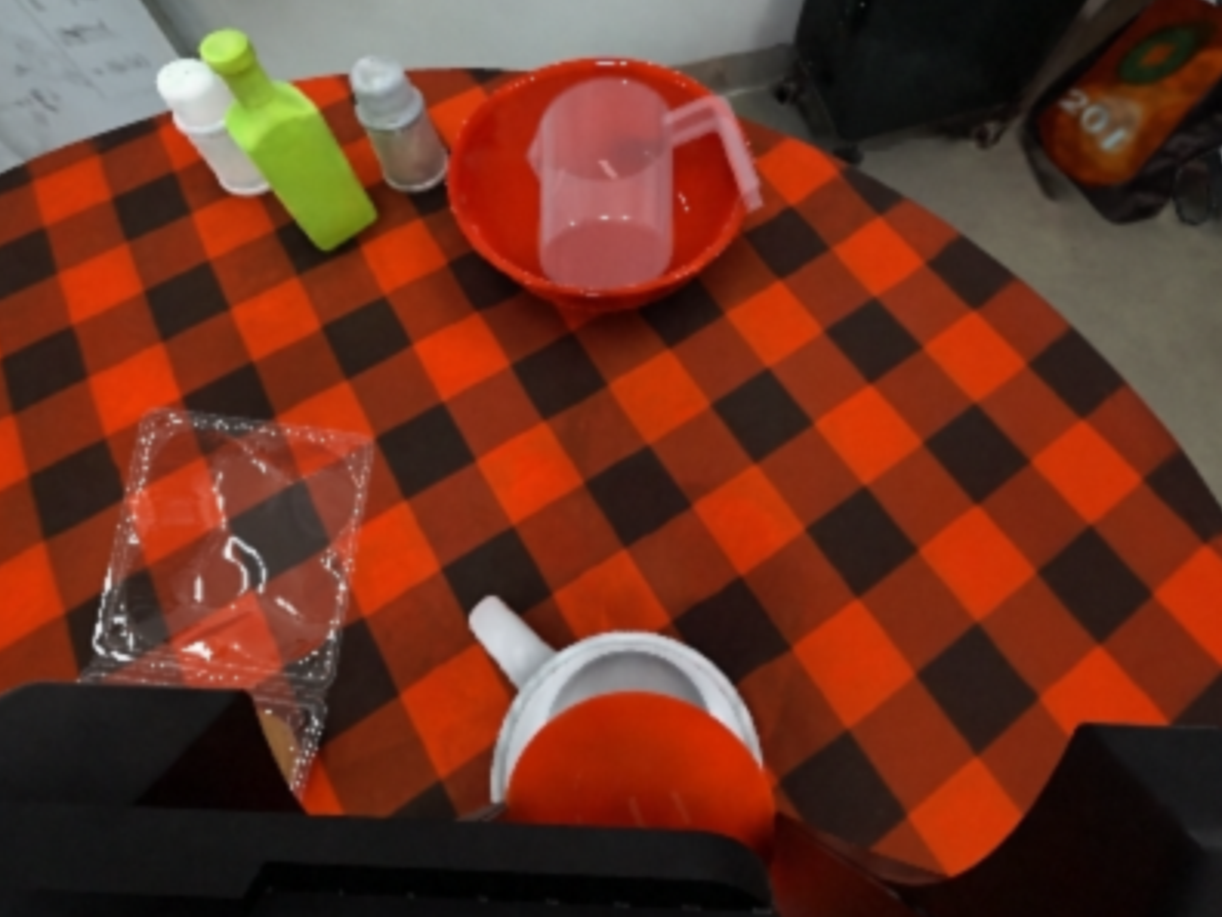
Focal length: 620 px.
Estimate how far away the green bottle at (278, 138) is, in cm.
30.3
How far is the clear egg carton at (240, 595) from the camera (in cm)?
27.8
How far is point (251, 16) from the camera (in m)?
1.04
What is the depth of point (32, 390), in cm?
34.2
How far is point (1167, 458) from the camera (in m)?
0.33
